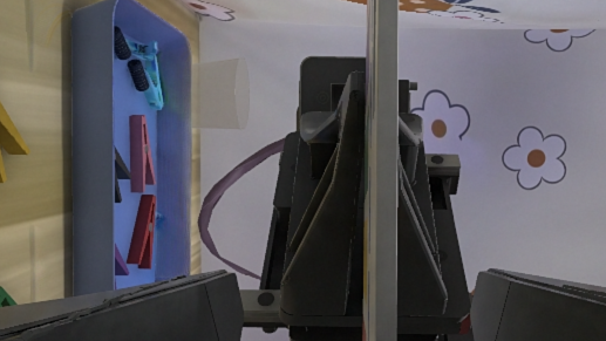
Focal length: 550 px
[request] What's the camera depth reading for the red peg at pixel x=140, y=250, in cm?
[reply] 53.0 cm
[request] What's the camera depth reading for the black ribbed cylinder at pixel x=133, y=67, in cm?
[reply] 51.9 cm
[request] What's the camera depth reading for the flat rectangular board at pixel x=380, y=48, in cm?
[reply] 7.8 cm
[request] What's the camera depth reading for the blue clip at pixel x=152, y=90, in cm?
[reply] 55.8 cm
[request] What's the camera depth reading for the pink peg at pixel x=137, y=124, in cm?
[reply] 52.8 cm
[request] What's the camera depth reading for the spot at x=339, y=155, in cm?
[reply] 13.3 cm
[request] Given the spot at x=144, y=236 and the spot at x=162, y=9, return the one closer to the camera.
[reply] The spot at x=144, y=236
